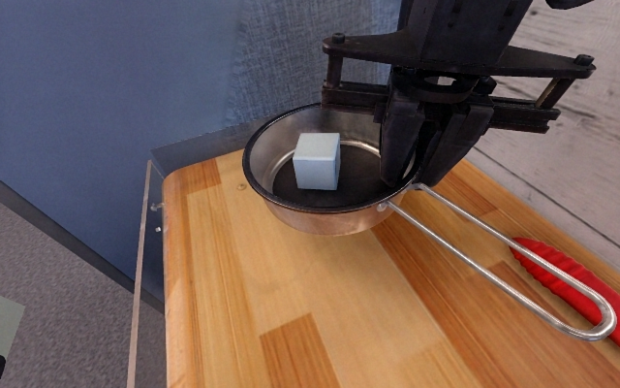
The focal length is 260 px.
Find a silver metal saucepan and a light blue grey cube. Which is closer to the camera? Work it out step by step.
Silver metal saucepan: at (270, 162), depth ≈ 17.0 cm
Light blue grey cube: at (318, 156), depth ≈ 13.7 cm
Comparison: 13.7 < 17.0
Closer to the camera: light blue grey cube
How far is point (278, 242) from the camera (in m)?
0.182
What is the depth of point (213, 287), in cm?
16.3
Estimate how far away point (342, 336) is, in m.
0.138
